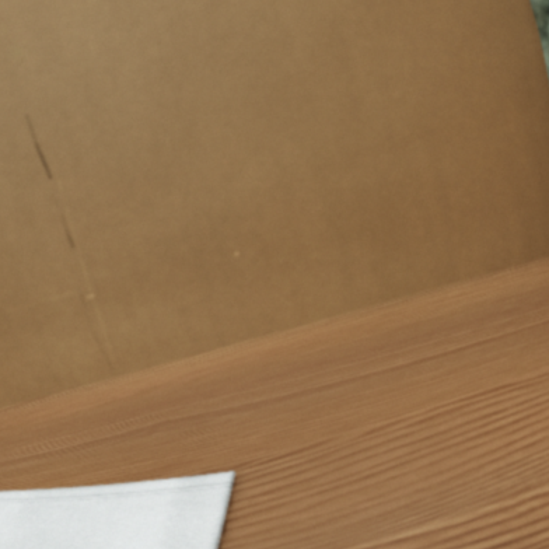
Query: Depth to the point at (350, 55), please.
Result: 539mm
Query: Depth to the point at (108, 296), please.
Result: 583mm
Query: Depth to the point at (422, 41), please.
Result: 541mm
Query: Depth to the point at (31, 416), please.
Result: 554mm
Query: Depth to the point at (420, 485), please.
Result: 298mm
